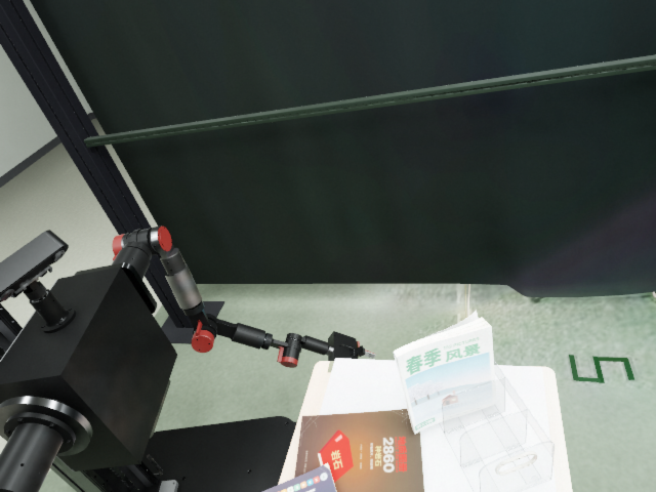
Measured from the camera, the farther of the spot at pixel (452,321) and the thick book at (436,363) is the spot at pixel (452,321).
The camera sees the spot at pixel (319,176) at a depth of 1.97 m.
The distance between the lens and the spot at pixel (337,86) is 1.70 m.
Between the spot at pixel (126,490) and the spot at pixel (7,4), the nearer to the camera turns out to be the spot at pixel (126,490).
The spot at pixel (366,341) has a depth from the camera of 2.19 m.
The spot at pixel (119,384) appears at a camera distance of 0.99 m.
